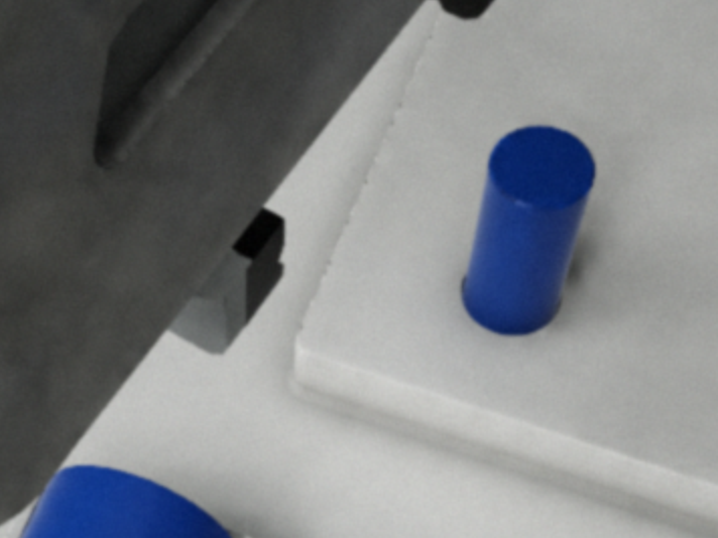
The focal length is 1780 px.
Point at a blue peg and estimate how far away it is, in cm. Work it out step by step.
Position in the image: (515, 285)
Opposite edges: (478, 216), (574, 244)
Apparent span = √((574 - 478)² + (244 - 216)²) = 100 px
Actual span ≈ 1.6 cm
Depth = focal length · actual span / apparent span = 1780 · 1.6 / 100 = 28.5 cm
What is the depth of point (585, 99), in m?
0.32
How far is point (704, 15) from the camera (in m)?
0.33
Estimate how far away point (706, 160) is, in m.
0.31
